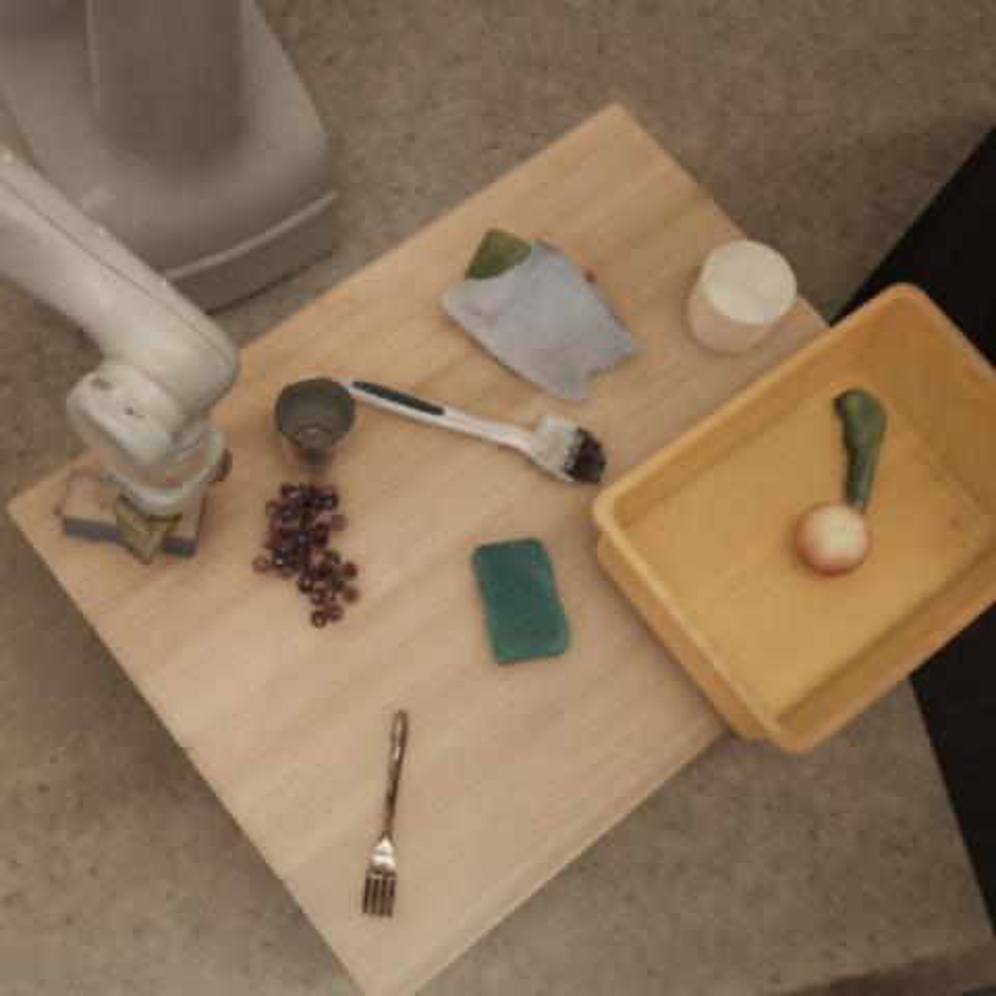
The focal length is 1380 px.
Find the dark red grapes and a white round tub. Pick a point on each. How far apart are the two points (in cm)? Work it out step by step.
Dark red grapes: pixel (303, 494), depth ≈ 132.9 cm
White round tub: pixel (762, 293), depth ≈ 144.2 cm
Gap in the image plane ≈ 51.8 cm
Depth gap = 144.2 - 132.9 = 11.3 cm
Distance = √(gap in the image plane² + depth gap²) = √(51.8² + 11.3²) = 53.0 cm
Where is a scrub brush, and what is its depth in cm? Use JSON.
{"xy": [557, 449], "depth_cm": 134.4}
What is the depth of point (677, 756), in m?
1.292
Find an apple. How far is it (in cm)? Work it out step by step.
Location: (831, 526)
Opposite edges: (792, 539), (870, 539)
Apparent size = 870 - 792 = 78 px
True size ≈ 7.1 cm
Depth = focal length · true size / apparent size = 1380 · 7.1 / 78 = 125.6 cm
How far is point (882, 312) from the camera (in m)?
1.332
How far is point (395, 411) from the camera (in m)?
1.392
